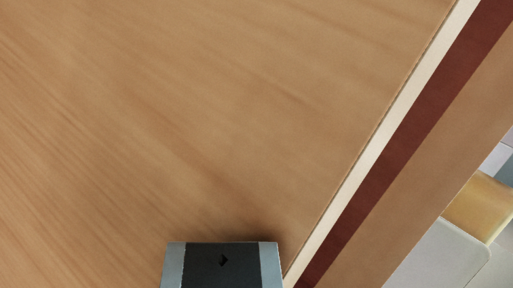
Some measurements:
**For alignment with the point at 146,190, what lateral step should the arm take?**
left by 2.8 cm

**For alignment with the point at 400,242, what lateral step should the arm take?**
right by 5.9 cm

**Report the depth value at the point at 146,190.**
13.7 cm

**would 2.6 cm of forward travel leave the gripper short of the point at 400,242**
no

